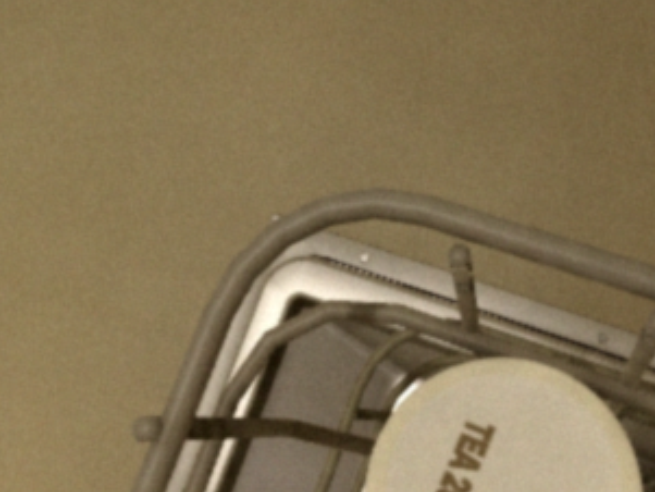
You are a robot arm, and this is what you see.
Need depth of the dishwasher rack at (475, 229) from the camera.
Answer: roughly 159 millimetres
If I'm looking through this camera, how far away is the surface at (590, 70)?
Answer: roughly 770 millimetres
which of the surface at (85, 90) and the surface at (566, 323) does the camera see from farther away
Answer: the surface at (85, 90)
